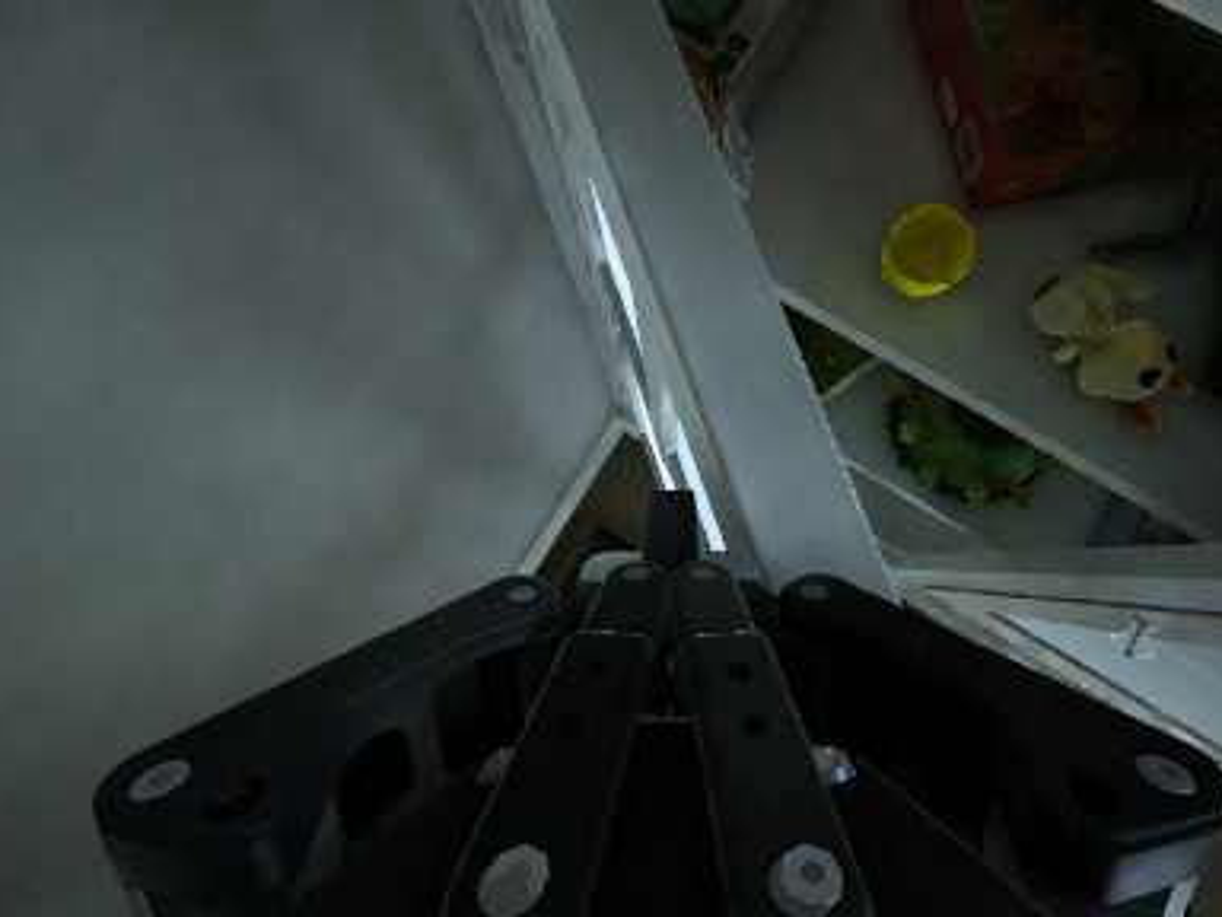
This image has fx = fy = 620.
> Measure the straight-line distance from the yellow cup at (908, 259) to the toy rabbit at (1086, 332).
about 121 mm
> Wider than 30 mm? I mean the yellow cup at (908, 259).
yes
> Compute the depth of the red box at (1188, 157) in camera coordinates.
about 428 mm
